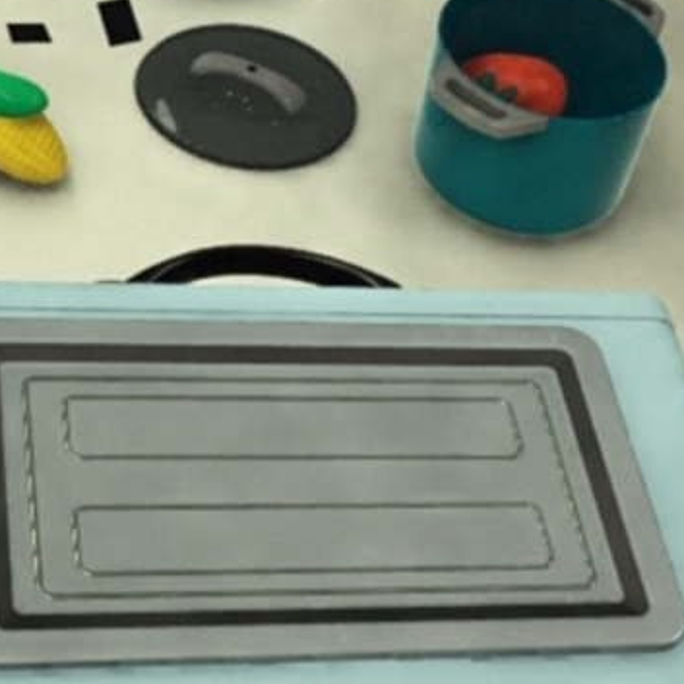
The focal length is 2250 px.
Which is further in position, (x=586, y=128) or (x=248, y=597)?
(x=586, y=128)

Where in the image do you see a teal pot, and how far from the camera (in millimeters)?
(485, 144), 1049 millimeters

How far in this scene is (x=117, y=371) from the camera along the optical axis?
0.697 m

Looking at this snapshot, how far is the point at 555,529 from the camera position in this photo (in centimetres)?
68.2

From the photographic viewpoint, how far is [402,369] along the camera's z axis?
720mm

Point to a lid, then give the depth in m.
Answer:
[307, 119], 1.108 m

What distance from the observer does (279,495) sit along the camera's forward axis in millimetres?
673

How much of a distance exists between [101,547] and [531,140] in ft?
1.465

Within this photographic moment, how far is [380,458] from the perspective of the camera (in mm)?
690

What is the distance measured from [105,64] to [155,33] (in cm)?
3.9

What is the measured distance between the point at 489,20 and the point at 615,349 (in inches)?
15.97

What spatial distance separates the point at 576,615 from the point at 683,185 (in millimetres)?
519

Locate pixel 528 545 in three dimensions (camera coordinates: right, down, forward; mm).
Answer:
(56, 61, 676)

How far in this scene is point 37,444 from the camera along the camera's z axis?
671 mm

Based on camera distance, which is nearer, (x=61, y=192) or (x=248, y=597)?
(x=248, y=597)

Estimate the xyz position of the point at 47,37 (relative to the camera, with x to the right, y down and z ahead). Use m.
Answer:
(-0.149, -0.153, 1.133)

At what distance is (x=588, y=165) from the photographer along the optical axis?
105.2 centimetres

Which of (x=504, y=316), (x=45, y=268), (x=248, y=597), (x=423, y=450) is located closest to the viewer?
(x=248, y=597)

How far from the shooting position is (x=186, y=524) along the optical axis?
2.162 ft
